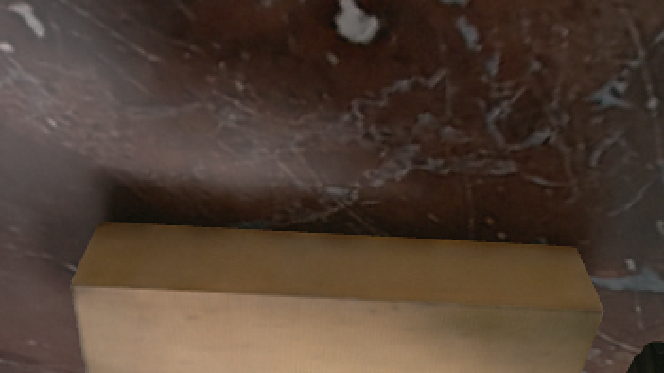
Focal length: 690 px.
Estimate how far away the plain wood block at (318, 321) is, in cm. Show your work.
Physical size ~ 7.5 cm
Endpoints: (73, 309), (595, 336)
Apparent size = sqrt((595 - 73)**2 + (336 - 309)**2) = 523 px
Distance = focal length * physical size / apparent size = 690 * 7.5 / 523 = 9.9 cm
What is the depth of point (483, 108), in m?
0.096
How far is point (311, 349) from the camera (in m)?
0.101
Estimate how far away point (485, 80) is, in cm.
9.4
